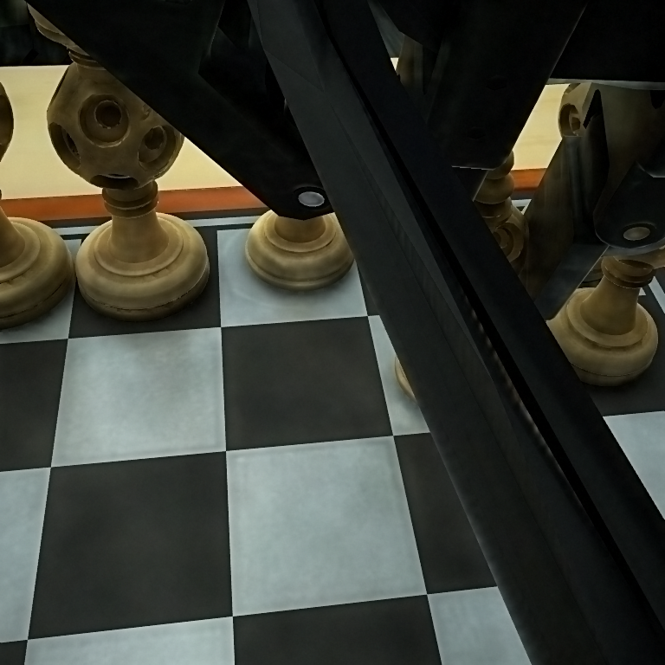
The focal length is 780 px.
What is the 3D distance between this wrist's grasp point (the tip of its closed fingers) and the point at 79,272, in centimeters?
10.7

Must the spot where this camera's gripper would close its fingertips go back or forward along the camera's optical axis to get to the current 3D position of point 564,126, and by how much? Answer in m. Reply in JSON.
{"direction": "forward", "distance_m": 0.032}

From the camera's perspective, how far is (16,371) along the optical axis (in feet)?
0.645

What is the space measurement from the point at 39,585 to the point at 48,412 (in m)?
0.044

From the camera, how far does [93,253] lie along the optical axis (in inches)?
8.30

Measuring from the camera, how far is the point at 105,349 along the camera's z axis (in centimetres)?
20.2

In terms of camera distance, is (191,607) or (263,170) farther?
(191,607)

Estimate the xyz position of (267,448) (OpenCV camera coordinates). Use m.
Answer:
(-0.015, 0.027, 0.183)

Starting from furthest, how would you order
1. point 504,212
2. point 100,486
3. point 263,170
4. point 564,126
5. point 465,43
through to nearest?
1. point 564,126
2. point 100,486
3. point 504,212
4. point 263,170
5. point 465,43

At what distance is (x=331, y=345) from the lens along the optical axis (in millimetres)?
205

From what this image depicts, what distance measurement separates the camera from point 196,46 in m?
0.085

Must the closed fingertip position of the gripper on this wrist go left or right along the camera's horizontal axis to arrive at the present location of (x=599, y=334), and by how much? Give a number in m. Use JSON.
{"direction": "right", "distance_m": 0.036}

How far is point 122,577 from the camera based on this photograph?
161 millimetres

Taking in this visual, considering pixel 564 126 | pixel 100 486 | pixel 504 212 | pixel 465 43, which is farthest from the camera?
pixel 564 126

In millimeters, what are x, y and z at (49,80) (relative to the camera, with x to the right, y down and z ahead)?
(-119, -106, 325)

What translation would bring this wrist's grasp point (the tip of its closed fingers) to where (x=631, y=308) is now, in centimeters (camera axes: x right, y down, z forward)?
(4.3, 0.5, 2.3)

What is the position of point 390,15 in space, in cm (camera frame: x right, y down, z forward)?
(0.7, -3.7, 8.9)

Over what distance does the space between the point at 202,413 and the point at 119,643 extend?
5.7cm

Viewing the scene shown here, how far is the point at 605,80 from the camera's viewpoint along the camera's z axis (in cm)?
9.3

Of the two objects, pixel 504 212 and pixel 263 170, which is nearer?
pixel 263 170

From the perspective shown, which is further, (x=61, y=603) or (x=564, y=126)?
(x=564, y=126)

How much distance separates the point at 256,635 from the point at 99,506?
0.046m

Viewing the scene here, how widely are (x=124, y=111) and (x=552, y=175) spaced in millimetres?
93

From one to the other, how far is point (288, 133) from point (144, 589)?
102 mm

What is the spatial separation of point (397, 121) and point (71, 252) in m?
0.205

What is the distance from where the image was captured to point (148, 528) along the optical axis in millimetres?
168

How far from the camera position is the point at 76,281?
0.716 feet
